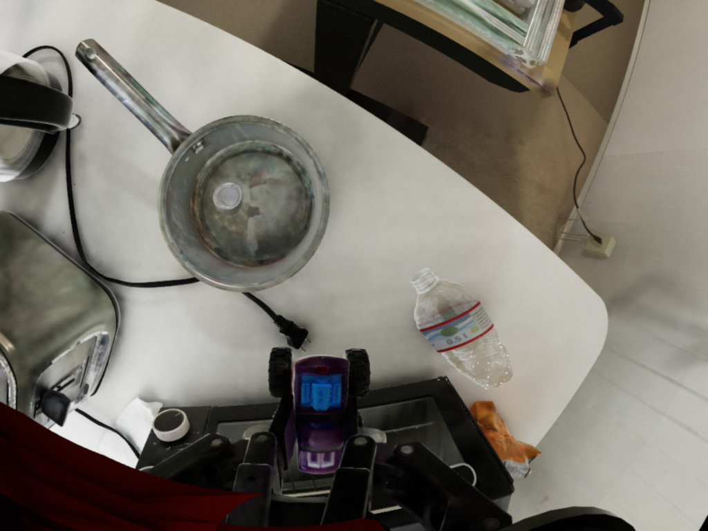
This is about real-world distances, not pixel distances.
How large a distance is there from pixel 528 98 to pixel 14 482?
1.47m

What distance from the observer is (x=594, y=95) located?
3.860ft

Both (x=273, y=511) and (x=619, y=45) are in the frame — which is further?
(x=619, y=45)

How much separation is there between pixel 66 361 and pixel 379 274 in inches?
14.00

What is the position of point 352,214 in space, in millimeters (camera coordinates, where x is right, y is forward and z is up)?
(-1, 385, 55)

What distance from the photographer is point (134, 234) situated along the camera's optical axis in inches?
13.87

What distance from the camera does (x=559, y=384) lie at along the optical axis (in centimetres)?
47.8

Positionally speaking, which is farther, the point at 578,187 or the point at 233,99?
the point at 578,187

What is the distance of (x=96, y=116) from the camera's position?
1.044 ft

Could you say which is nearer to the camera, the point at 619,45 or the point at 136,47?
the point at 136,47

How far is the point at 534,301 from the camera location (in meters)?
0.44

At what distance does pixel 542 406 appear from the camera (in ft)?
1.58

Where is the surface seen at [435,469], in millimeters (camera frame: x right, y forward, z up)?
(29, 111, -73)

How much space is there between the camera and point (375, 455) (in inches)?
5.03

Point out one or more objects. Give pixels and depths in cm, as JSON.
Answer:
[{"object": "empty plastic bottle", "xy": [482, 351], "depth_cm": 38.5}, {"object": "toy car", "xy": [313, 377], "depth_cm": 15.5}, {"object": "silver pot", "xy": [223, 247], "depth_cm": 36.8}, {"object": "bottle cap", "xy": [223, 191], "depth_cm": 35.6}, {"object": "power cord", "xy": [69, 183], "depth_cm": 32.3}]

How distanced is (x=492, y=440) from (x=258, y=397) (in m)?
0.31

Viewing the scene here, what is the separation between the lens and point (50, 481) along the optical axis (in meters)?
0.01

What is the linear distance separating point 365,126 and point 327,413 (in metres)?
0.31
